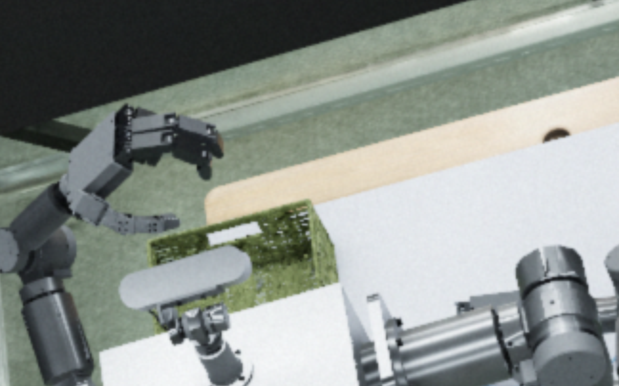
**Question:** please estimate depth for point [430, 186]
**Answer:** Roughly 15.6 ft from the viewpoint.

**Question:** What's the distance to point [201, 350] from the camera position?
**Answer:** Depth: 12.2 ft.

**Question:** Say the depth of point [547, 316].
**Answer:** Maybe 12.4 ft.

